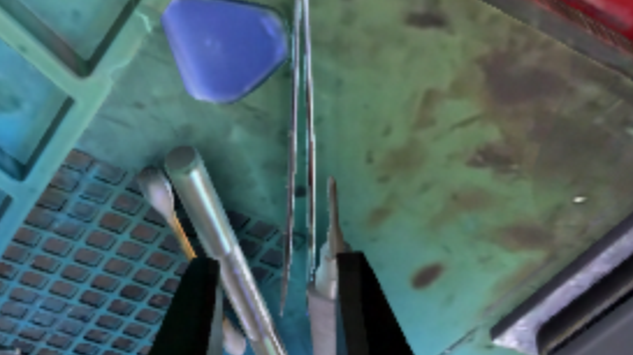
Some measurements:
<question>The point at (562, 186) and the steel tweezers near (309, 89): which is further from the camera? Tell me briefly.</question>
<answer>The point at (562, 186) is deeper.</answer>
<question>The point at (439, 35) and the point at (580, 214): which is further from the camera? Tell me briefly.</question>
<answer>The point at (580, 214) is deeper.</answer>
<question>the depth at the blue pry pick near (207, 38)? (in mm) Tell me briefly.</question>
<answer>That's 191 millimetres.</answer>
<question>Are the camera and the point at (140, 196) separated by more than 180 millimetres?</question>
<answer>yes</answer>
